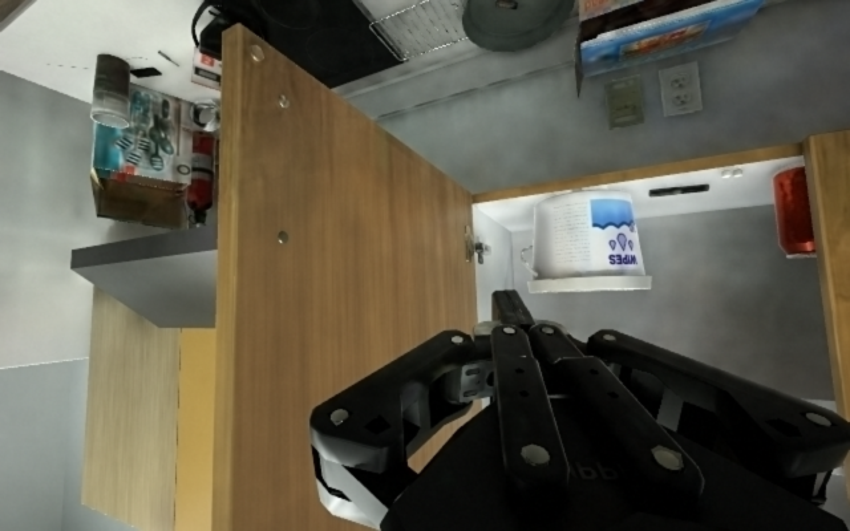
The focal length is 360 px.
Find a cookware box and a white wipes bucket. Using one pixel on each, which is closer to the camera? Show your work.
Cookware box: at (134, 153), depth ≈ 109.1 cm
White wipes bucket: at (582, 219), depth ≈ 57.1 cm
Compare the depths: 57.1 < 109.1
Closer to the camera: white wipes bucket
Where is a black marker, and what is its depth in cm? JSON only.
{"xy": [683, 190], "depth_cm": 56.8}
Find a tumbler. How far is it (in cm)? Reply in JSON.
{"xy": [110, 89], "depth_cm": 96.5}
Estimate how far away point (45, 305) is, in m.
1.097
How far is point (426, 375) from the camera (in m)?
0.105
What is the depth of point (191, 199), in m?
1.376
